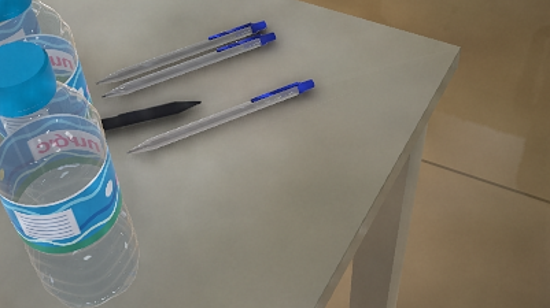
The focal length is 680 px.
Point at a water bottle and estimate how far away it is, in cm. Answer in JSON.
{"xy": [72, 180], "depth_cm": 30.4}
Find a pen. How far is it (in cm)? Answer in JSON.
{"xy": [172, 70], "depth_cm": 50.6}
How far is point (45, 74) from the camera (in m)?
0.285
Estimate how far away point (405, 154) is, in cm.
44.9
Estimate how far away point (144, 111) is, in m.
0.476
